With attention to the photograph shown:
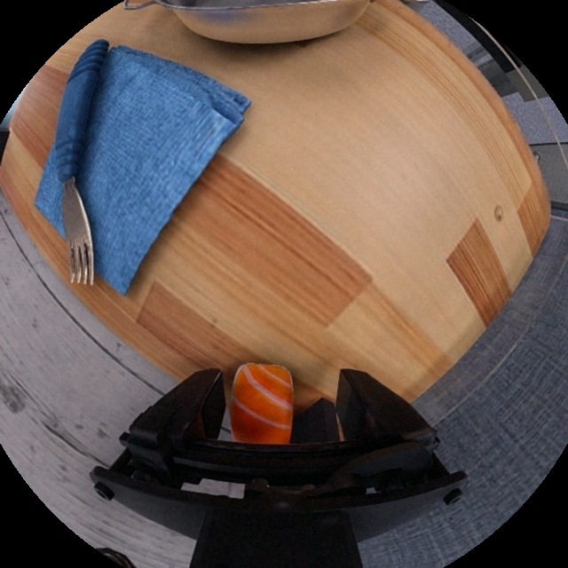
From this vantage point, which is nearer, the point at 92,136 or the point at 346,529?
the point at 346,529

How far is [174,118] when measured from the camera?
62mm

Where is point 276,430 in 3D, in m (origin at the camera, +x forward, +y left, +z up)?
(0.086, 0.003, -0.066)

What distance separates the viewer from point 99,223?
7.6 centimetres

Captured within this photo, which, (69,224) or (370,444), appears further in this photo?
(69,224)

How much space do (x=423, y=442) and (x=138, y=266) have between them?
0.392 ft

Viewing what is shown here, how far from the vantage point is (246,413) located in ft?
0.282

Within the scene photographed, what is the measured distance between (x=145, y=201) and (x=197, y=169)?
2.5 centimetres

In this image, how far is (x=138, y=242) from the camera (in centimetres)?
7.9

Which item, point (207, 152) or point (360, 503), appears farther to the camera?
point (207, 152)

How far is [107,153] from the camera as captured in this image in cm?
6.5

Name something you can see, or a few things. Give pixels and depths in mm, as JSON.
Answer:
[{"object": "fork", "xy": [67, 168], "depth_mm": 56}, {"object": "toy salmon sushi", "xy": [258, 411], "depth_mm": 86}]

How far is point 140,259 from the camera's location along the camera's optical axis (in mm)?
82

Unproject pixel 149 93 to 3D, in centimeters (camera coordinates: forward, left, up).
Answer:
(5.7, 5.6, 7.9)

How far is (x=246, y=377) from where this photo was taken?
92 millimetres

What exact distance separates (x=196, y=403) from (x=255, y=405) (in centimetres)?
3.3

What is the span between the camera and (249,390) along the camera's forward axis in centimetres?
8.9

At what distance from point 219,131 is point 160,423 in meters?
0.096
